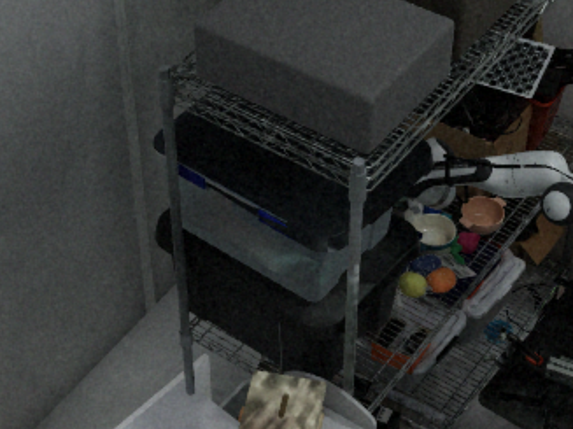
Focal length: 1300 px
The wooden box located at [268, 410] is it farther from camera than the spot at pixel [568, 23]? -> no
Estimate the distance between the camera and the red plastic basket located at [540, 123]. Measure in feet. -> 12.5 ft
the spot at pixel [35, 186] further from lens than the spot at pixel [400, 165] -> yes
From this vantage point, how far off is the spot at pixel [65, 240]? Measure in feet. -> 12.4 ft
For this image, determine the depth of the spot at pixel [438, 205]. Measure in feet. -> 10.9 ft
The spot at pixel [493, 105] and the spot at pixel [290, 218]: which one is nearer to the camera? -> the spot at pixel [290, 218]
